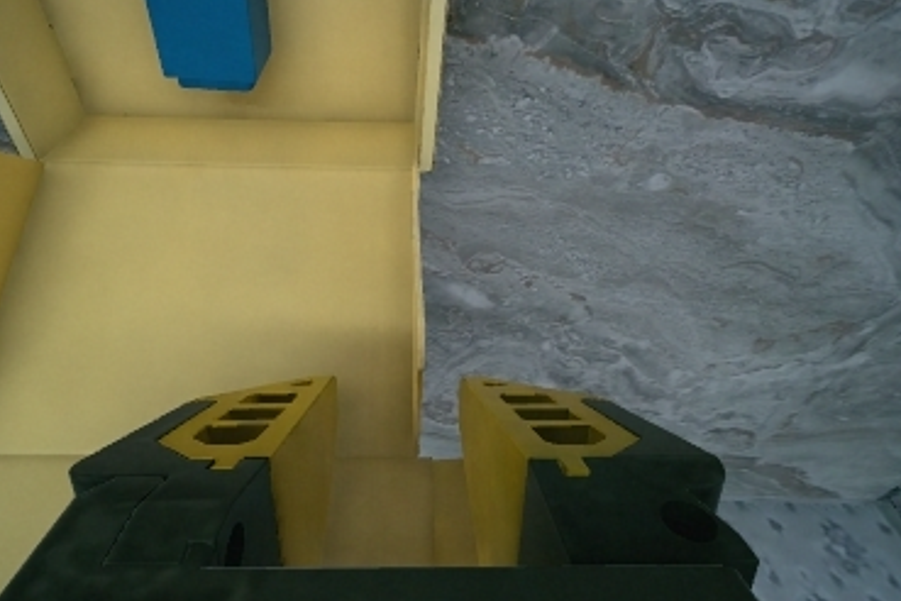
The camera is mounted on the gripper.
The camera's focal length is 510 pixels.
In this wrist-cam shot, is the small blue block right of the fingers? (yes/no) No.
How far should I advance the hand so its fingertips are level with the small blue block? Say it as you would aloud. Seven centimetres.
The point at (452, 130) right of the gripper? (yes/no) Yes.
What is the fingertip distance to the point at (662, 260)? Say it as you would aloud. Twenty-one centimetres.
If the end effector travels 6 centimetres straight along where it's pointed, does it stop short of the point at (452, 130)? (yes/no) Yes.
